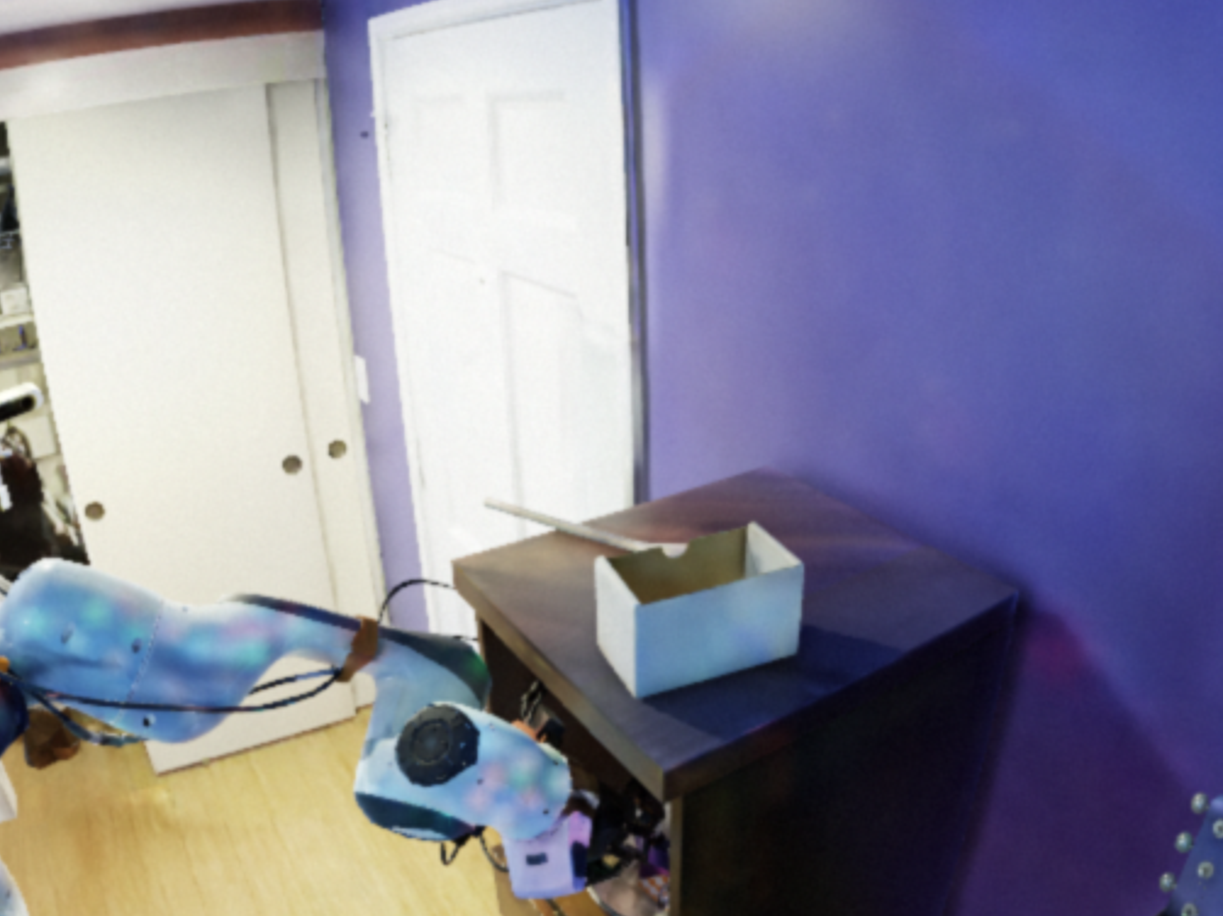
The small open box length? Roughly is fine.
17 centimetres
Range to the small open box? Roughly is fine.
69 centimetres
